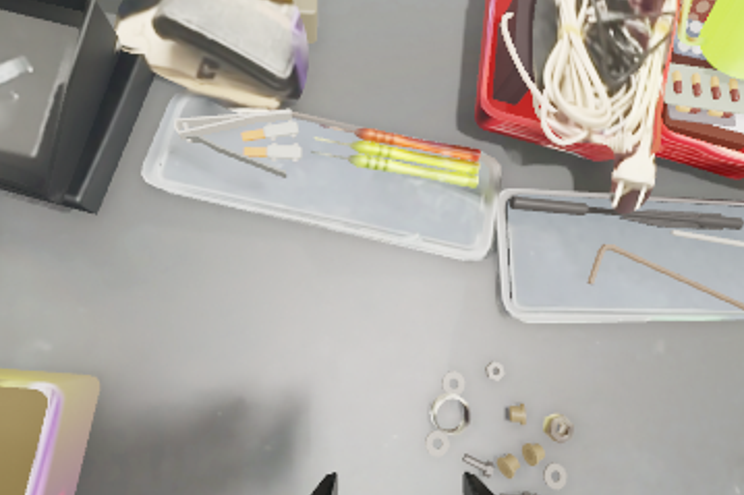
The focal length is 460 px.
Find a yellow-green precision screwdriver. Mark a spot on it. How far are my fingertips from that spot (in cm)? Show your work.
Where the fingertips would meet: pixel (400, 483), depth ≈ 10.4 cm
Yellow-green precision screwdriver: pixel (405, 156), depth ≈ 34.1 cm
Forward = object depth - fingertip depth = 34.1 - 10.4 = 23.7 cm
Right of the fingertips ≈ 1.2 cm
Down from the fingertips ≈ -11.1 cm
Distance = √(forward² + right² + down²) = √(23.7² + 1.2² + (-11.1)²) = 26.2 cm
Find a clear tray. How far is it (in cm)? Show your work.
Pixel: (340, 195)
Edges: (155, 135), (497, 211)
Apparent span = √((497 - 155)² + (211 - 135)²) = 350 px
Actual span ≈ 25.4 cm
Distance from the camera = focal length · actual span / apparent span = 460 · 25.4 / 350 = 33.4 cm
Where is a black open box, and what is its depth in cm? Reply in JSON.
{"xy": [17, 92], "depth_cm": 29.4}
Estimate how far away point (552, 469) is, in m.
0.309
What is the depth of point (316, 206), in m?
0.330
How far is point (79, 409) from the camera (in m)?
0.260
